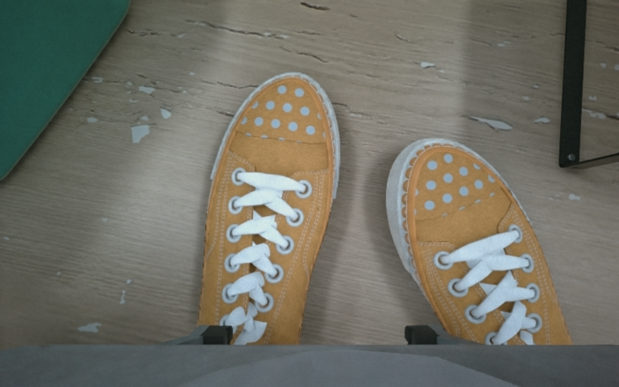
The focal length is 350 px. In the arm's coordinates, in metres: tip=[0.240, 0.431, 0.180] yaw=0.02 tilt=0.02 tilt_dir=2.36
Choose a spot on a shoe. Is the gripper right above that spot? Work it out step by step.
Shoe: pixel (467, 236)
Going straight down, the gripper lands at: (317, 293)
Gap right in the picture ~ 0.090 m
Gap up in the picture ~ 0.044 m
Picture right, in the arm's axes = (cos(yaw), sin(yaw)) = (cos(0.02), sin(0.02)) = (1.000, 0.020)
Picture up, in the arm's axes = (-sin(yaw), cos(yaw)) = (-0.020, 1.000)
Move = gap right * picture right + gap up * picture up = 0.090 * (1.000, 0.020) + 0.044 * (-0.020, 1.000) = (0.089, 0.046) m
Target = tip + move = (0.240, 0.431) + (0.089, 0.046) = (0.329, 0.477) m
Length of the move = sqrt(0.089**2 + 0.046**2) = 0.100 m
Lined up (within 0.02 m)? 0.100 >= 0.02, so no
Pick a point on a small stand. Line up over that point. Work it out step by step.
Small stand: pixel (575, 17)
Going straight down, the gripper lands at: (317, 293)
Gap right in the picture ~ 0.197 m
Gap up in the picture ~ 0.208 m
Picture right, in the arm's axes = (cos(yaw), sin(yaw)) = (cos(0.02), sin(0.02)) = (1.000, 0.020)
Picture up, in the arm's axes = (-sin(yaw), cos(yaw)) = (-0.020, 1.000)
Move = gap right * picture right + gap up * picture up = 0.197 * (1.000, 0.020) + 0.208 * (-0.020, 1.000) = (0.193, 0.212) m
Target = tip + move = (0.240, 0.431) + (0.193, 0.212) = (0.433, 0.643) m
Length of the move = sqrt(0.193**2 + 0.212**2) = 0.287 m
Lined up already (within 0.02 m)? 0.287 >= 0.02, so no
